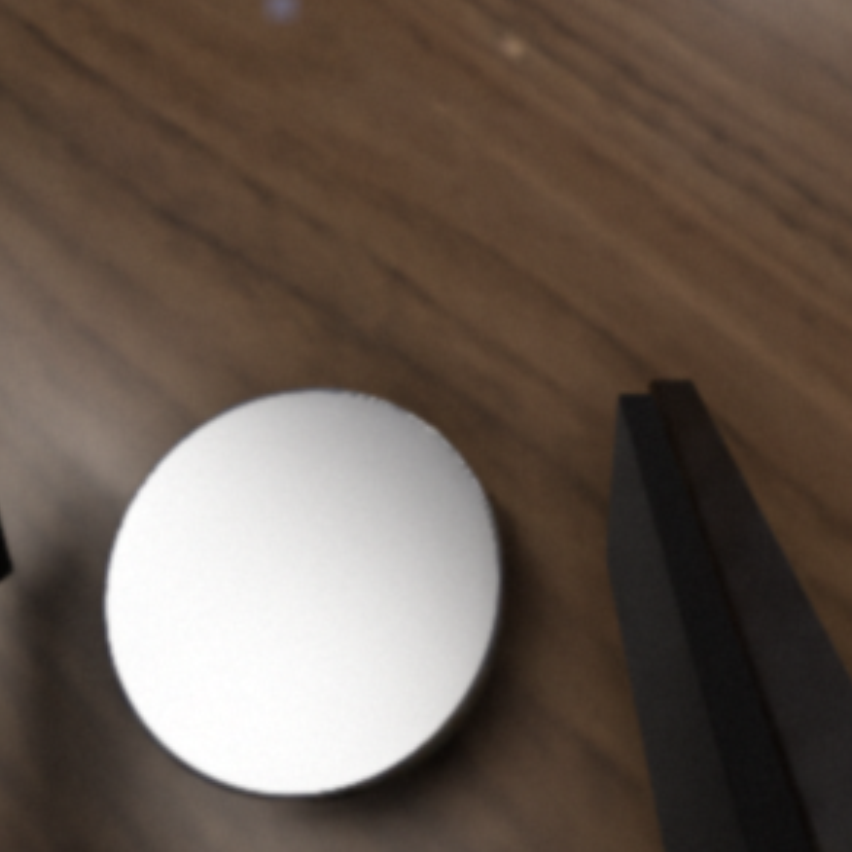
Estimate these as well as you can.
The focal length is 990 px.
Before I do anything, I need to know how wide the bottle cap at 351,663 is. It measures about 1.5 in.
